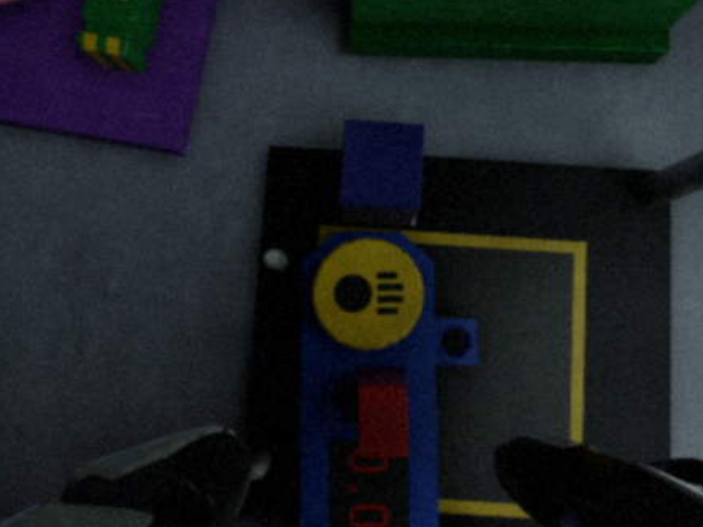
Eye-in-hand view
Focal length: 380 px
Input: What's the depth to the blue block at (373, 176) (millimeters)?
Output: Somewhere near 134 millimeters.
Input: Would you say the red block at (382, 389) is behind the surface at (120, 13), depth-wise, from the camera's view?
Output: no
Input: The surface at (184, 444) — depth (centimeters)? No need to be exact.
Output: About 10 centimeters.
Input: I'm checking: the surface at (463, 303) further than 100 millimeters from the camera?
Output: yes
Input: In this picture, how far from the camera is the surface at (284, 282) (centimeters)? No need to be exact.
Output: Looks like 16 centimeters.
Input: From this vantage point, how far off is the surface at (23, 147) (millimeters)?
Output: It's about 178 millimeters away.
